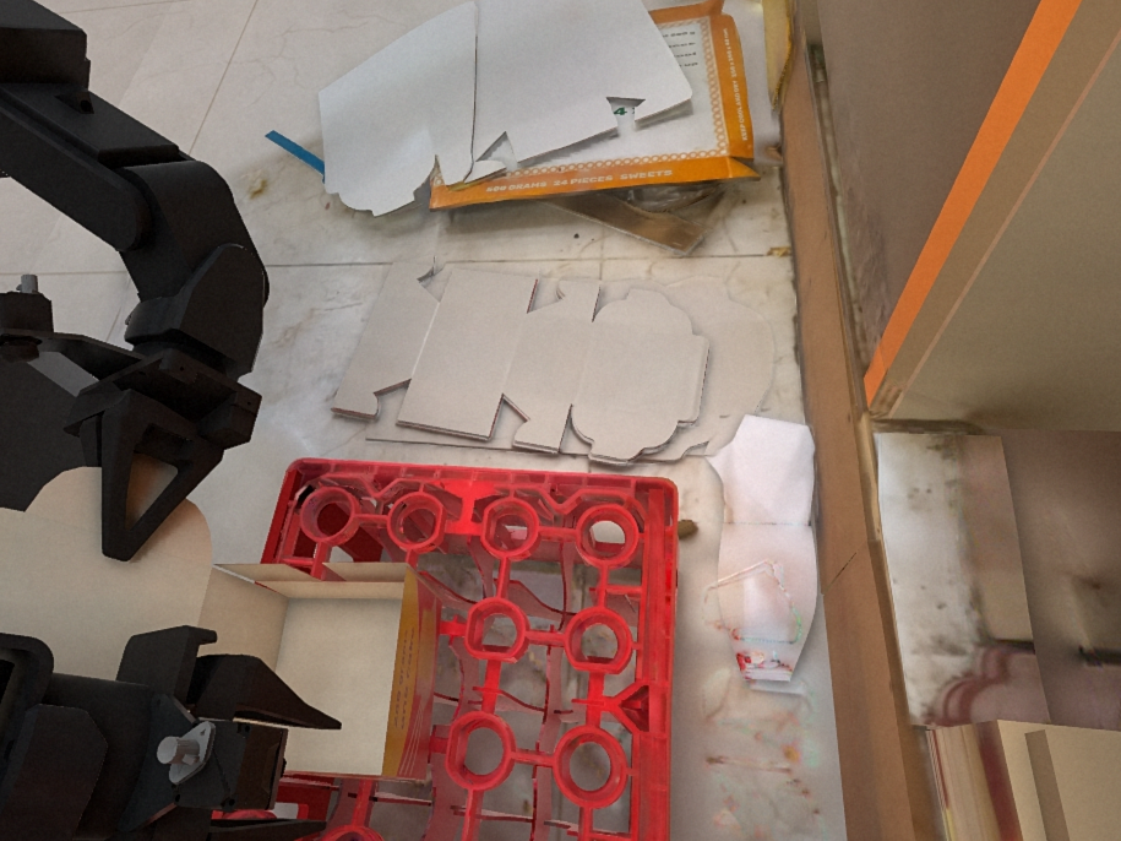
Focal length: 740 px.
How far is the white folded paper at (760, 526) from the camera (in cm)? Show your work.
Physical size ≈ 23.5 cm
Endpoints: (758, 416), (764, 679)
Size in the image = sqrt((764 - 758)^2 + (679 - 416)^2) = 263 px
Depth = focal length * physical size / size in the image = 740 * 23.5 / 263 = 66.1 cm
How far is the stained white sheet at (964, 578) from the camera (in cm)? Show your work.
Physical size ≈ 8.3 cm
Endpoints: (888, 592), (1022, 568)
Size in the image = sqrt((1022 - 888)^2 + (592 - 568)^2) = 136 px
Depth = focal length * physical size / size in the image = 740 * 8.3 / 136 = 45.2 cm
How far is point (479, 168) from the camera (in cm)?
91.4
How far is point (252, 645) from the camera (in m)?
0.464
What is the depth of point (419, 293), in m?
0.883
